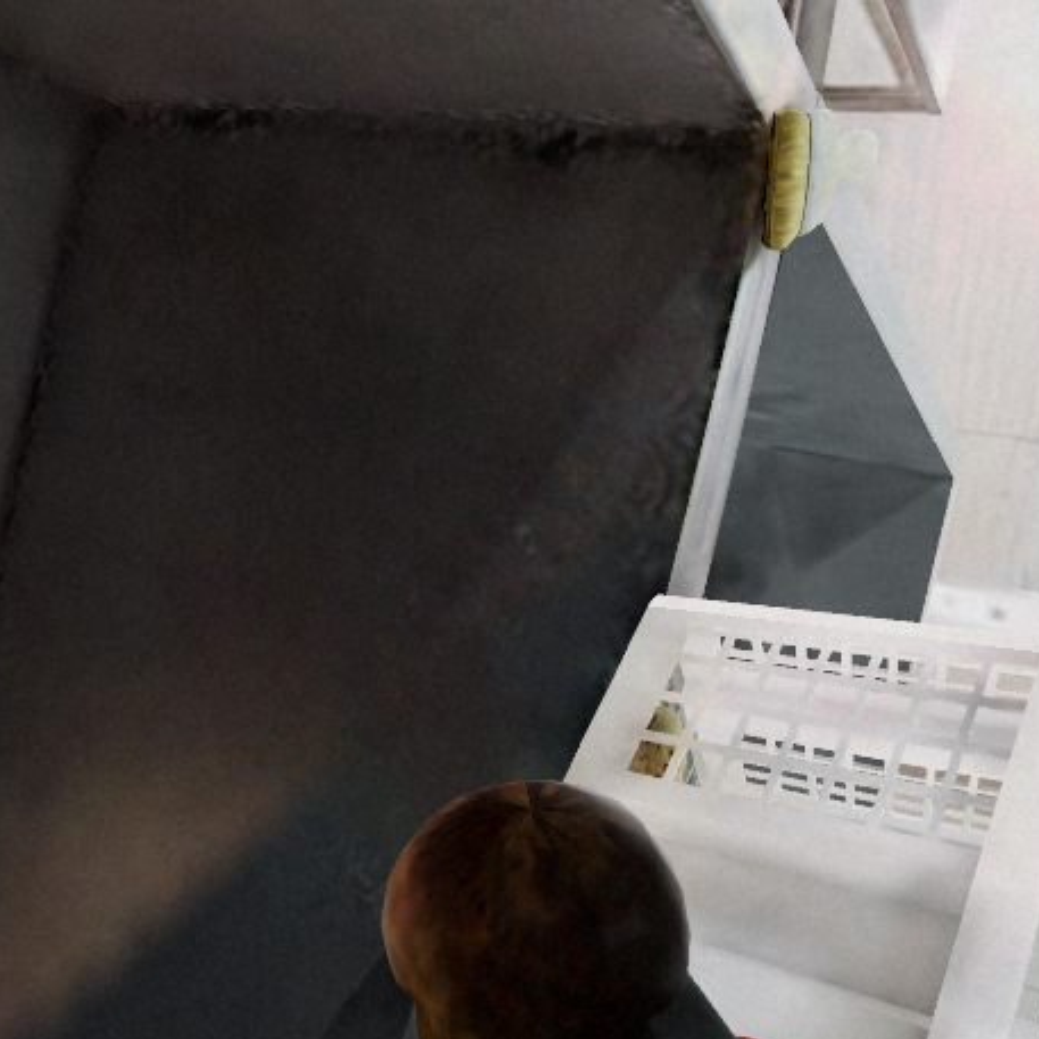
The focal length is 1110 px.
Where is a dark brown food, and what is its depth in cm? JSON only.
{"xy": [569, 958], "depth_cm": 8.1}
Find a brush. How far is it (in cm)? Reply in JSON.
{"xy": [799, 180], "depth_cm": 45.3}
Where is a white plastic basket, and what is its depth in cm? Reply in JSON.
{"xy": [926, 978], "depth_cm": 33.8}
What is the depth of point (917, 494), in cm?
140.7
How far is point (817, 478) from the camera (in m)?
1.460
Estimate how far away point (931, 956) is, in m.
0.342
